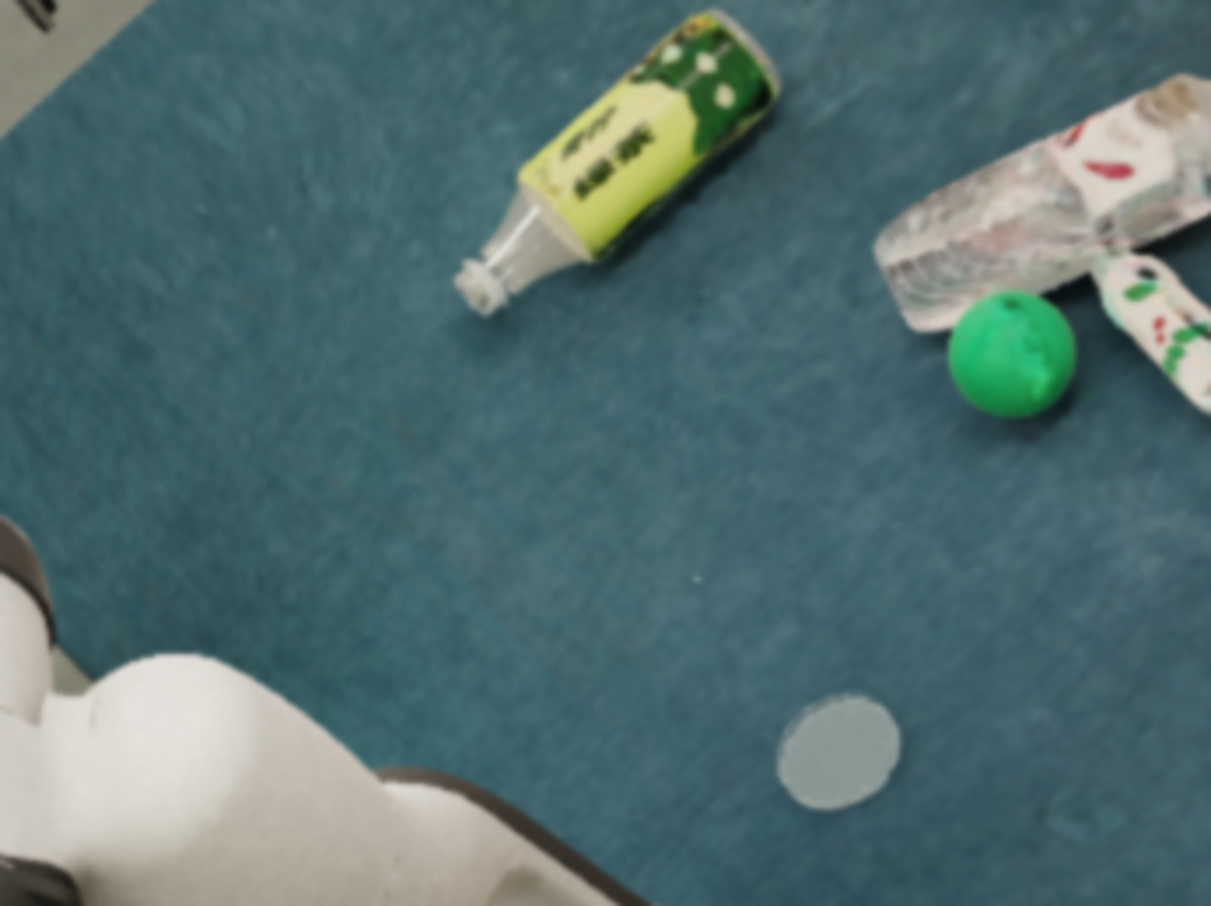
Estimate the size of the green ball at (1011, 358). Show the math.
Real span ≈ 6.2 cm
Opposite edges: (1011, 290), (1011, 415)
Span in pixels = 415 - 290 = 125 px
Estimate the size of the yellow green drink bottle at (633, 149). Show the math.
Real span ≈ 19.2 cm
Opposite edges: (490, 279), (755, 39)
Span in pixels = √((755 - 490)² + (279 - 39)²) = 358 px
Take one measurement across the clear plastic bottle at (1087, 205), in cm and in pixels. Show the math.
Real span ≈ 6.3 cm
Opposite edges: (1054, 136), (1107, 247)
Span in pixels = √((1107 - 1054)² + (247 - 136)²) = 123 px
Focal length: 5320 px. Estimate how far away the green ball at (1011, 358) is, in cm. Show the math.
Depth = focal length × real span / span in pixels = 5320 × 6.2 / 125 = 263.9 cm
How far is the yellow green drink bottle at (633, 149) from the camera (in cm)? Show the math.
Depth = focal length × real span / span in pixels = 5320 × 19.2 / 358 = 285.3 cm
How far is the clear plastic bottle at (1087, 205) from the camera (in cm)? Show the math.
Depth = focal length × real span / span in pixels = 5320 × 6.3 / 123 = 272.5 cm
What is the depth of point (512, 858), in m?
2.074
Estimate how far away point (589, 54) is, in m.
2.955
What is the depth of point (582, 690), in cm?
269.9
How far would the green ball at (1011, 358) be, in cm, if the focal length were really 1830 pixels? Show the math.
Depth = focal length × real span / span in pixels = 1830 × 6.2 / 125 = 90.8 cm
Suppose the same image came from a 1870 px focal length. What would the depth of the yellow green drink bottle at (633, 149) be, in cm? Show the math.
Depth = focal length × real span / span in pixels = 1870 × 19.2 / 358 = 100.3 cm
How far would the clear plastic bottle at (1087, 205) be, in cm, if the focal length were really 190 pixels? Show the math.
Depth = focal length × real span / span in pixels = 190 × 6.3 / 123 = 9.7 cm
